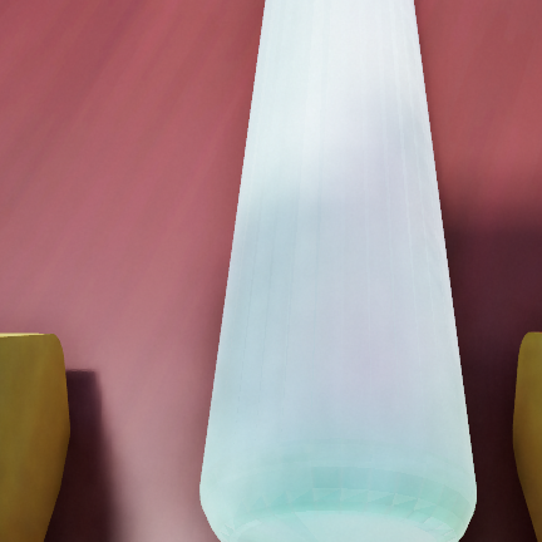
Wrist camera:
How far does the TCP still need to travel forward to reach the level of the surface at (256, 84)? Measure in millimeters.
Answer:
~14 mm
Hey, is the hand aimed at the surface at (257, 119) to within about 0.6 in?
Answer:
no
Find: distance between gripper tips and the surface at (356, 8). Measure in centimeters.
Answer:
~4.1 cm
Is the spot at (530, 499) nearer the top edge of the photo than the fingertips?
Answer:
no
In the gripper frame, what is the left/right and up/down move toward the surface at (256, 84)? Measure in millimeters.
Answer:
left 3 mm, then up 30 mm
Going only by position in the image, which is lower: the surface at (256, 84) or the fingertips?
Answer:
the fingertips
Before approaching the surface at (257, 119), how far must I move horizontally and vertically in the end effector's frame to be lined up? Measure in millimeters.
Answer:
left 3 mm, then up 27 mm
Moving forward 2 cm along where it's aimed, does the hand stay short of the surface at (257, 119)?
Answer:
no
